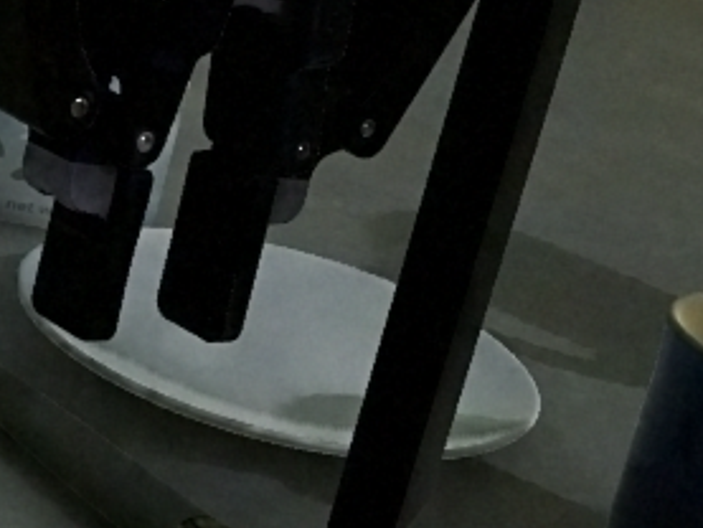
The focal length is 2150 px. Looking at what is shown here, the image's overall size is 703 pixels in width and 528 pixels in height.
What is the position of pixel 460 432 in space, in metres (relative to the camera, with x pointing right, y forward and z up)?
(0.027, 0.540, -0.042)

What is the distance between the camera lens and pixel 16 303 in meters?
0.573

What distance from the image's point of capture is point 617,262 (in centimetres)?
76.2

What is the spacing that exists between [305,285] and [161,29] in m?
0.207

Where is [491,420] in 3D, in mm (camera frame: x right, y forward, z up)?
(36, 551, -40)

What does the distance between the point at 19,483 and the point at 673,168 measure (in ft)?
1.652

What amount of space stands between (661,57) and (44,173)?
2.533 feet

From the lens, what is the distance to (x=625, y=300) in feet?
2.367

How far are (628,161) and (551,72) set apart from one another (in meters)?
0.765

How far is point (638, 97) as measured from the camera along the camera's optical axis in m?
1.043

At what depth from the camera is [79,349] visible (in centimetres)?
51.4

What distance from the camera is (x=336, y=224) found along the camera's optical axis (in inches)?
28.23

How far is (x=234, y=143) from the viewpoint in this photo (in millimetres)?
462

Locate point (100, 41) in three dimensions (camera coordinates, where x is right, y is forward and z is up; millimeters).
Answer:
(-50, 429, 44)

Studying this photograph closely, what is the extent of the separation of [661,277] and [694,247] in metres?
0.055

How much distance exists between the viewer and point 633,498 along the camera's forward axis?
0.485m

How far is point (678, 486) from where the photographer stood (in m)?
0.472
